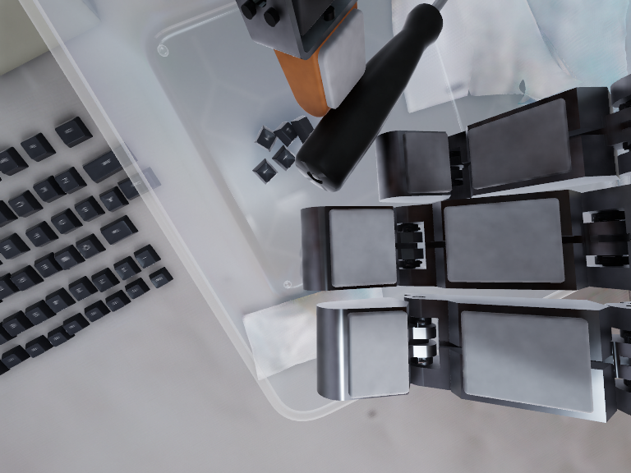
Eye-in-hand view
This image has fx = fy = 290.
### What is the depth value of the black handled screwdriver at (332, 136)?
11.0 cm

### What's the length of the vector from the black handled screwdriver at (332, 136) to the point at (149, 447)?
38.9 cm

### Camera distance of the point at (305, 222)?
10.3 cm

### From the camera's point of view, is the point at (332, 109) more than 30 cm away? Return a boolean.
false

